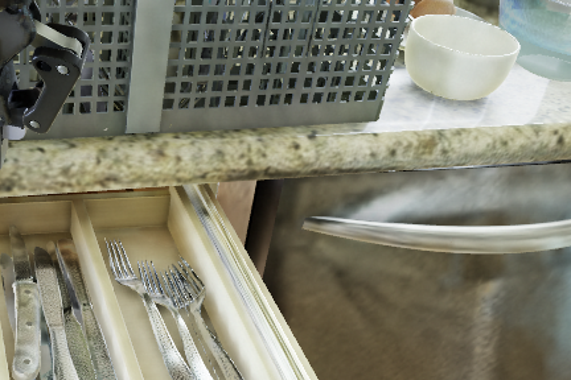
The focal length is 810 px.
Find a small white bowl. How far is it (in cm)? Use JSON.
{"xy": [481, 63], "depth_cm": 76.9}
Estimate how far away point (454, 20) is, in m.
0.848
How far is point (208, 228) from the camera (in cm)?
72.2
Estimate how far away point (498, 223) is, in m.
0.881
